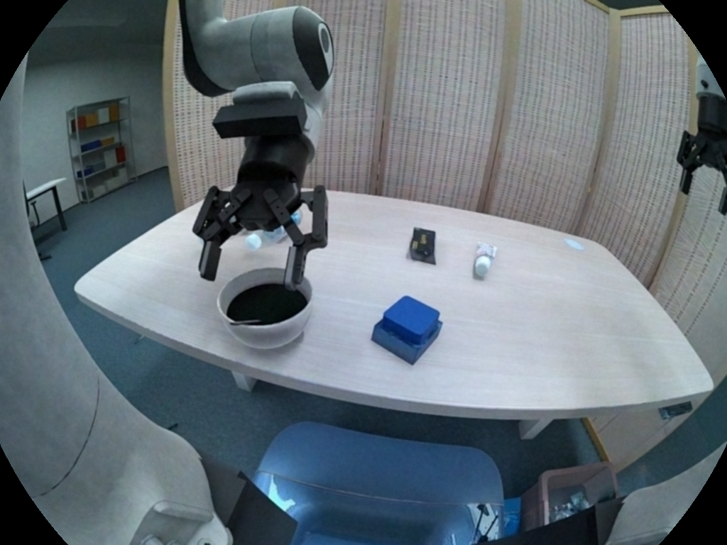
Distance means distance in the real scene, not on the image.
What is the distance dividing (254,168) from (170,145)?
75.6cm

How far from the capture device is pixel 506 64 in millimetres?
722

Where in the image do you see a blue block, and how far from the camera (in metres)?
(409, 320), 0.321 metres

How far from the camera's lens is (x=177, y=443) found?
0.542 ft

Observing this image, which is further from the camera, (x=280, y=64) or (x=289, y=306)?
(x=289, y=306)

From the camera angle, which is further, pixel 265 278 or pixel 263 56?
pixel 265 278

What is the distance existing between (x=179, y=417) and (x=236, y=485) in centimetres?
96.2

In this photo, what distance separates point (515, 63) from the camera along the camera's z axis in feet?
2.311

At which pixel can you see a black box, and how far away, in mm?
(427, 238), 564 mm

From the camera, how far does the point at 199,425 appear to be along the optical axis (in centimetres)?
80.0

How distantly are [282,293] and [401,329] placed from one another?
16.0cm

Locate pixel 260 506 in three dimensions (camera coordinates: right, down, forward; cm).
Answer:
(-12.3, 28.1, 23.3)

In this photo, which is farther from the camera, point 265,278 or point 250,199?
point 265,278

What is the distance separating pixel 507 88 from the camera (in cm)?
76.8

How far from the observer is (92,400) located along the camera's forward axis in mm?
79

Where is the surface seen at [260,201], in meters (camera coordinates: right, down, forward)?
(-0.104, -0.072, 0.262)

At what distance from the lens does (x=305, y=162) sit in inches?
11.27

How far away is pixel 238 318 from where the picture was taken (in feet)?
0.997

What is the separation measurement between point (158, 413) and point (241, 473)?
0.999 metres
